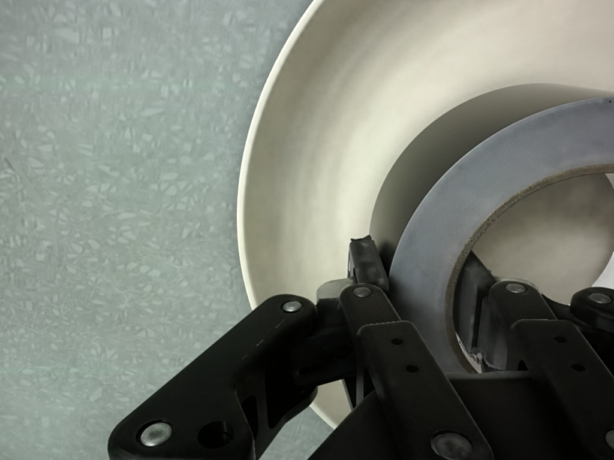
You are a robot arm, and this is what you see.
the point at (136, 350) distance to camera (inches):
9.7
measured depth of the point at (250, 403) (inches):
4.2
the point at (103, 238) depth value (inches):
9.0
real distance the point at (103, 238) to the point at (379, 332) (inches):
6.6
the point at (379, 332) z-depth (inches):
4.0
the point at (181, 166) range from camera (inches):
8.5
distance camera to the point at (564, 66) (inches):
7.4
